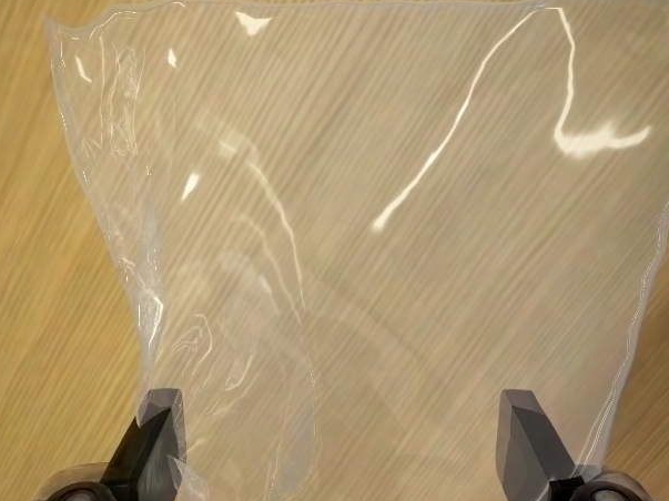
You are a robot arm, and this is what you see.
the plastic bag at (398,173) camera range - 0.111 m
the spot at (24,463) depth (from camera) - 0.413 m
which farther the spot at (17,81) or the spot at (122,391) - the spot at (122,391)
depth reading for the spot at (48,316) - 0.383 m
distance camera to the spot at (80,392) - 0.397 m
